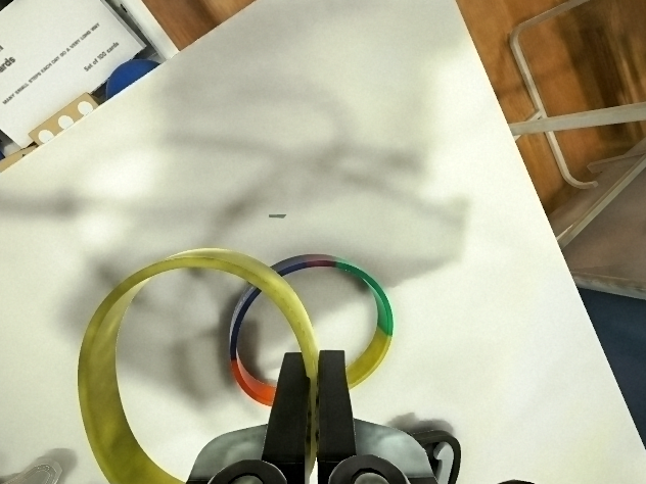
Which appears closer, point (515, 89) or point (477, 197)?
point (477, 197)

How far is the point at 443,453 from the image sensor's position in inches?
6.59

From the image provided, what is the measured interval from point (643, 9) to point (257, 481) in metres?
1.593

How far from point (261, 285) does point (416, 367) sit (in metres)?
0.119

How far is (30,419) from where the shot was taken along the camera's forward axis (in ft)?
0.410

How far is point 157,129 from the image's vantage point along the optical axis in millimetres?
116

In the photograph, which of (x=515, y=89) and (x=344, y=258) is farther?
(x=515, y=89)

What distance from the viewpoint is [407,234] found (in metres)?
0.150

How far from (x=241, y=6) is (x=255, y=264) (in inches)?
34.79

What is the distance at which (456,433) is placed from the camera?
0.184m

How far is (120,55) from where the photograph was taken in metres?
0.285

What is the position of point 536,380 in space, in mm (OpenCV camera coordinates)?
(119, 77, 191)

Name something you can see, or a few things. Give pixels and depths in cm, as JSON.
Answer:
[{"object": "yellow wristband", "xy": [105, 406], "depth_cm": 8.7}]

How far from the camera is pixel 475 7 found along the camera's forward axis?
2.989 feet

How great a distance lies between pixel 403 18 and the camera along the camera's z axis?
0.130 metres

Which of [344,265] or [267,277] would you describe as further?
[344,265]

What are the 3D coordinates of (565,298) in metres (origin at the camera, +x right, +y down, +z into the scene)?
(0.130, 0.030, 0.184)

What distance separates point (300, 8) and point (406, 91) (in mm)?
49
